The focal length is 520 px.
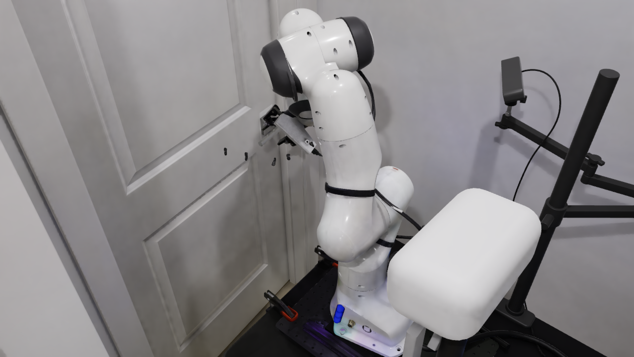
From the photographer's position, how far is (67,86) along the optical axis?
111.8 centimetres

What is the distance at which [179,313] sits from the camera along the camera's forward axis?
1793mm

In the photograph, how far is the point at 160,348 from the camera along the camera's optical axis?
69.85 inches

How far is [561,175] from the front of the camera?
1.04m

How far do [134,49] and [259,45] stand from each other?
1.501ft

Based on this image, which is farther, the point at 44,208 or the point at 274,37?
the point at 274,37

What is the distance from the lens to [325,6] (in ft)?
5.35

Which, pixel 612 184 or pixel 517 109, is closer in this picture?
pixel 612 184

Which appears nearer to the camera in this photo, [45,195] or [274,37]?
[45,195]

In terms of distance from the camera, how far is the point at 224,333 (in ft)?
6.90

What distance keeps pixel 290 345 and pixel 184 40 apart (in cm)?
81.0

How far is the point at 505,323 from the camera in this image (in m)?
1.32

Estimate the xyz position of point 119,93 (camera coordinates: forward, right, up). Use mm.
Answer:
(1242, -468, 200)

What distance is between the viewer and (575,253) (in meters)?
1.59

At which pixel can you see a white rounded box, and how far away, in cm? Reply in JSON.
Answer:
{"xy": [476, 222], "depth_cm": 54.5}

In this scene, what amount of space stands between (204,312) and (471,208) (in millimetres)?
1551

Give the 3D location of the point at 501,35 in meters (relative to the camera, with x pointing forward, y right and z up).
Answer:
(1.356, 0.477, 0.368)

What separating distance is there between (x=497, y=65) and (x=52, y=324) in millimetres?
1199
